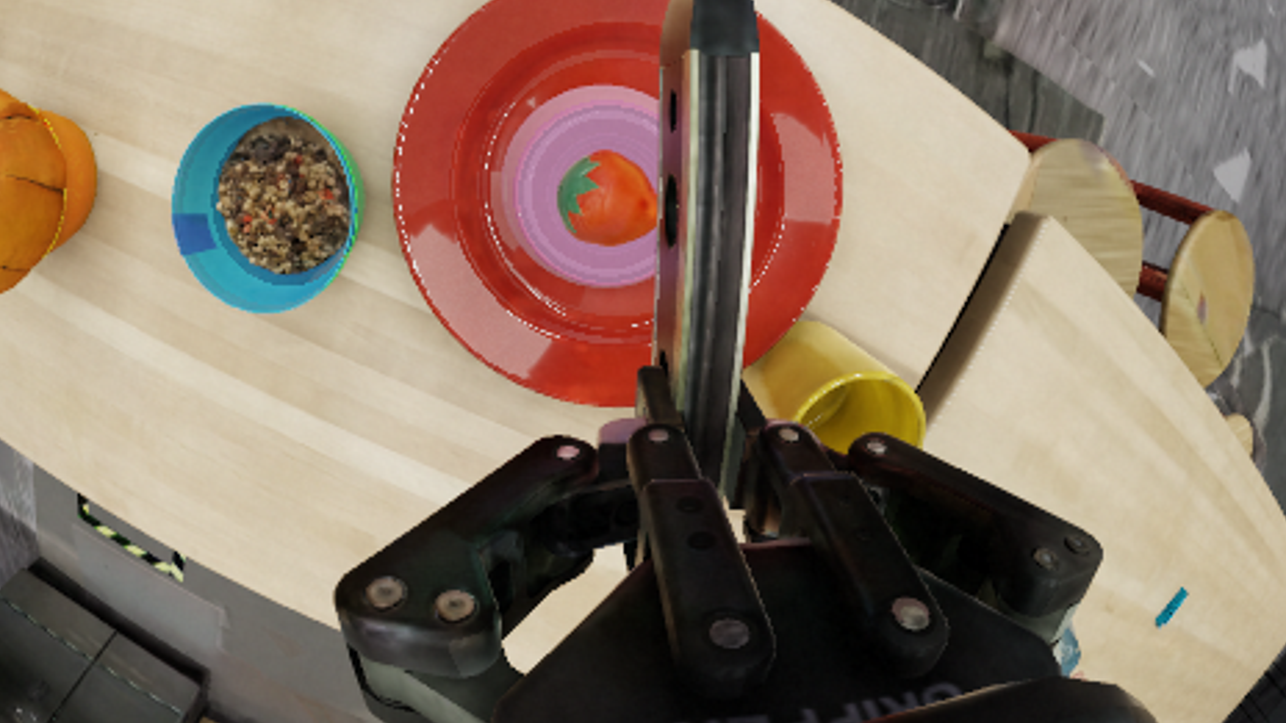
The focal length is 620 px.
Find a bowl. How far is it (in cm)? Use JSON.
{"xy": [209, 239], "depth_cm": 34.0}
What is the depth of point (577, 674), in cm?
6.9
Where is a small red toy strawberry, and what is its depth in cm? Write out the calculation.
Location: (586, 203)
Edge pixels: (606, 150), (606, 245)
Span in the image = 245 − 150 = 95 px
Physical span ≈ 4.3 cm
Depth = focal length × physical span / span in the image = 620 × 4.3 / 95 = 28.1 cm
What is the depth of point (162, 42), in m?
0.324
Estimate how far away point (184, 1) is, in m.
0.314
